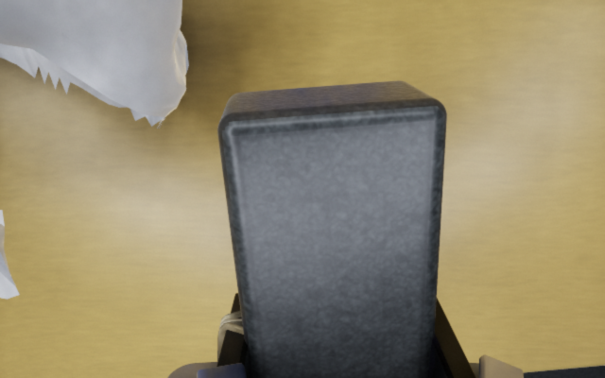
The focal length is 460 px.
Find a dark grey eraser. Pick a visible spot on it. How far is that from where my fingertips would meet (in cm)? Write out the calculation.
Where the fingertips would meet: pixel (333, 315), depth ≈ 14.8 cm
Dark grey eraser: pixel (352, 259), depth ≈ 10.8 cm
Forward = object depth − fingertip depth = 10.8 − 14.8 = -4.0 cm
Right of the fingertips ≈ 0.2 cm
Down from the fingertips ≈ -2.4 cm
Distance = √(forward² + right² + down²) = √((-4.0)² + 0.2² + (-2.4)²) = 4.7 cm
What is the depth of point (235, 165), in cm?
9.8
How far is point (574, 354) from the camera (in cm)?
26.3
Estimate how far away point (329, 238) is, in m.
0.106
